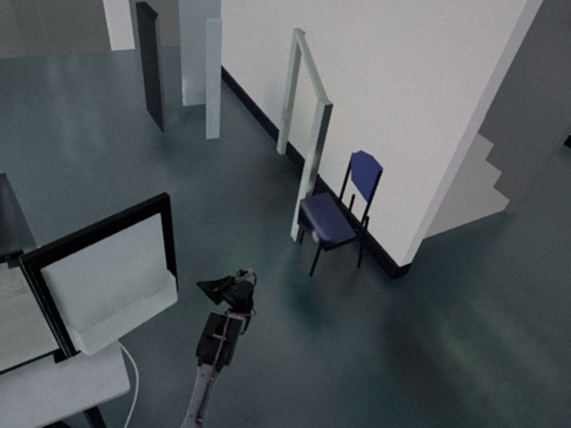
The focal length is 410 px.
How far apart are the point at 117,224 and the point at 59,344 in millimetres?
484

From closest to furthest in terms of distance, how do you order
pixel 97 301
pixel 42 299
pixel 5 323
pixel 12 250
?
pixel 12 250 → pixel 42 299 → pixel 97 301 → pixel 5 323

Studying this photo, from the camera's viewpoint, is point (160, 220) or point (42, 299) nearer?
point (42, 299)

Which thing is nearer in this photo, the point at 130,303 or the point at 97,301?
the point at 97,301

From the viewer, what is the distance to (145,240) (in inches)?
48.28

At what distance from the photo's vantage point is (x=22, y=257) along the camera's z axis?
984 millimetres

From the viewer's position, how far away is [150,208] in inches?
46.58

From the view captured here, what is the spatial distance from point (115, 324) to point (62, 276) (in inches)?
10.49

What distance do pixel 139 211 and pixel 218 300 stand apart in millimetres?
439

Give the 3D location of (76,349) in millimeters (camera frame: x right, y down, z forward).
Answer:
(-656, 426, 1272)

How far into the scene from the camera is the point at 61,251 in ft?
3.374

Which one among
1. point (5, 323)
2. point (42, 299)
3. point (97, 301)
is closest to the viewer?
point (42, 299)

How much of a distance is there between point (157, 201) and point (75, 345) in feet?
1.731

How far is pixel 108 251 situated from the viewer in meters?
1.141

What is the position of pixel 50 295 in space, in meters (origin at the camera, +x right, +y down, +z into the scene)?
(-0.625, 0.217, 1.079)

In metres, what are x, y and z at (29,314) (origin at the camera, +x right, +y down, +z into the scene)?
(-0.851, 0.334, 1.352)

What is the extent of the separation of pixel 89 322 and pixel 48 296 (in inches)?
8.10

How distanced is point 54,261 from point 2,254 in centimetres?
11.4

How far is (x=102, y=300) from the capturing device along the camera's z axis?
123.3cm

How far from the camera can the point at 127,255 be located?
1.203m

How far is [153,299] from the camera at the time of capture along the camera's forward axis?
1335 millimetres

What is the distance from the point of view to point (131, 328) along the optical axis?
1.336 metres

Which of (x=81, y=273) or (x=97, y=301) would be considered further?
(x=97, y=301)
